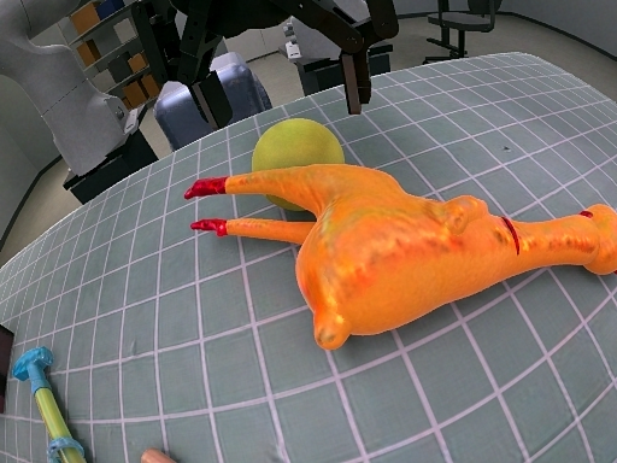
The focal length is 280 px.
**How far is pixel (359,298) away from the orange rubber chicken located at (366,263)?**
1.4 cm

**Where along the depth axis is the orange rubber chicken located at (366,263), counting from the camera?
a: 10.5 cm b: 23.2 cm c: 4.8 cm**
a

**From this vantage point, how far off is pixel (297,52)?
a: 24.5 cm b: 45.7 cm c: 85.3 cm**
b

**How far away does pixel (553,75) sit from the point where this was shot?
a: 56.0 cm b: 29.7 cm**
b

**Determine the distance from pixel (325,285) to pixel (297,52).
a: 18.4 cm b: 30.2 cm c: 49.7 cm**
c

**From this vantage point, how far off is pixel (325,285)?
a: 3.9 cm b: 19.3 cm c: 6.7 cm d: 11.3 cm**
d

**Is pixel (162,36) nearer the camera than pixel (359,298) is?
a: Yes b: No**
b

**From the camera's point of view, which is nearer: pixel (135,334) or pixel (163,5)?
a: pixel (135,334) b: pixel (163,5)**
b

